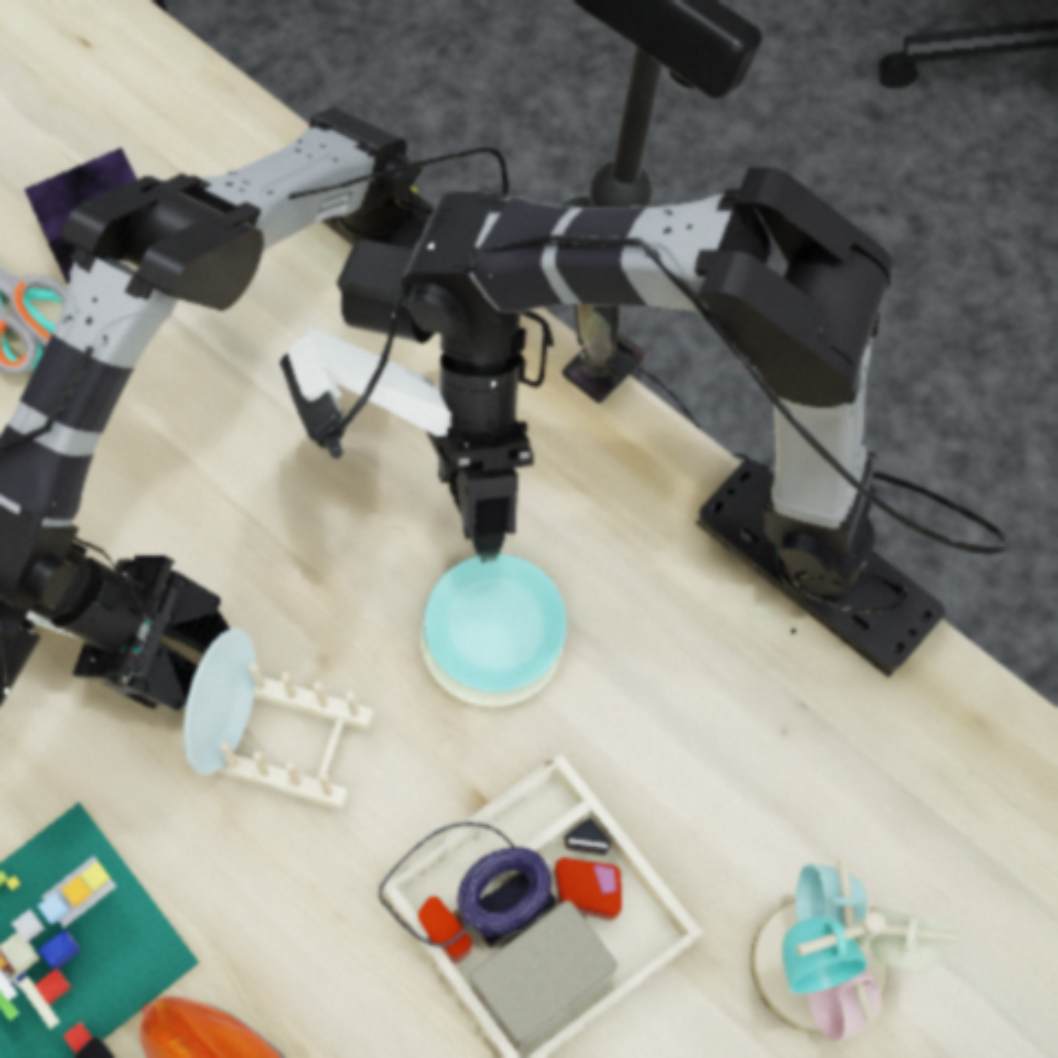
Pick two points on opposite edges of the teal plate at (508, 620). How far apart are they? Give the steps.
Physical size: about 11.5 cm
Opposite edges: (423, 622), (566, 622)
Size in the image = 566 - 423 = 143 px
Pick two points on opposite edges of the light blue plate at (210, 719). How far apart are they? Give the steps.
Physical size: about 11.5 cm
Opposite edges: (196, 773), (243, 630)
Size in the image = sqrt((243 - 196)^2 + (773 - 630)^2) = 151 px
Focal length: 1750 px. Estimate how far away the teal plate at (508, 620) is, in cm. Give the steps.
Distance = focal length * physical size / size in the image = 1750 * 11.5 / 143 = 140.7 cm
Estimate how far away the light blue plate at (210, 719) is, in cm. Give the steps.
Distance = focal length * physical size / size in the image = 1750 * 11.5 / 151 = 133.3 cm
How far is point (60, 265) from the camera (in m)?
1.53
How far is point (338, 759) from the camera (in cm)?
138.6
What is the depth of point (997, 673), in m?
1.38
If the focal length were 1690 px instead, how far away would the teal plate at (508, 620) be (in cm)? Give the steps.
Distance = focal length * physical size / size in the image = 1690 * 11.5 / 143 = 135.9 cm
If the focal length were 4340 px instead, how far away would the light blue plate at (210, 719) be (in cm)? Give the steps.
Distance = focal length * physical size / size in the image = 4340 * 11.5 / 151 = 330.5 cm
